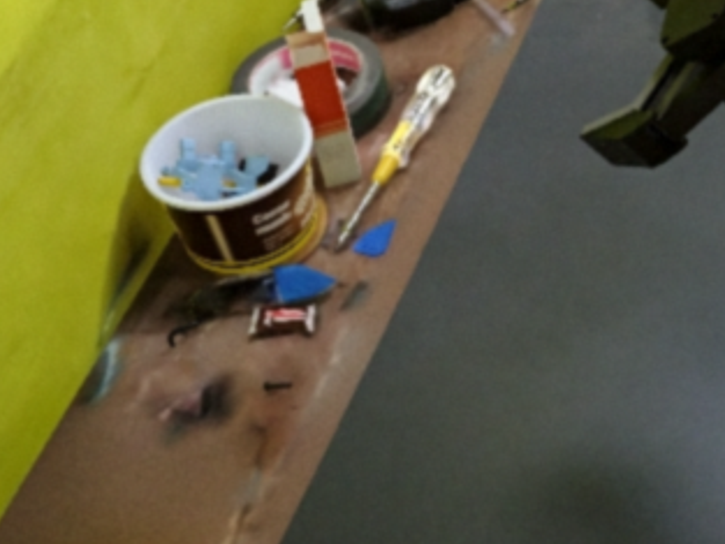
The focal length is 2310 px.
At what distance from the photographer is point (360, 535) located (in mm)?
1300

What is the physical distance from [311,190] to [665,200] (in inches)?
8.95

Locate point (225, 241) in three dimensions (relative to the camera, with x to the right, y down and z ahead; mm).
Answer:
(-87, -19, 1468)

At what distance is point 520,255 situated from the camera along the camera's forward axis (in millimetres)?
1442

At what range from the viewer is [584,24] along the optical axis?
1.604 m

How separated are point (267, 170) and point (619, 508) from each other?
0.378 m

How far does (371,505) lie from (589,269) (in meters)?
0.216

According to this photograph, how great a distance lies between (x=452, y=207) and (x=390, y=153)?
6.6 centimetres

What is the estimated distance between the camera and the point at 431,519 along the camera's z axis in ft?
4.255

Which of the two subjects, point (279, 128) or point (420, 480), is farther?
point (279, 128)

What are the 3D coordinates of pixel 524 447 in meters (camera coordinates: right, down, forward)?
(0.092, 0.100, 1.322)

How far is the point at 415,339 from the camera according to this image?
4.617 ft

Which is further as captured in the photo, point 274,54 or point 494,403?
point 274,54

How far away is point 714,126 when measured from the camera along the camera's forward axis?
1.494m

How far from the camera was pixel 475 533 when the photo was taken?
128.2cm

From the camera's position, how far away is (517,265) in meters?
1.436

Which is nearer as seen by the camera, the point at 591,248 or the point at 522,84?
the point at 591,248
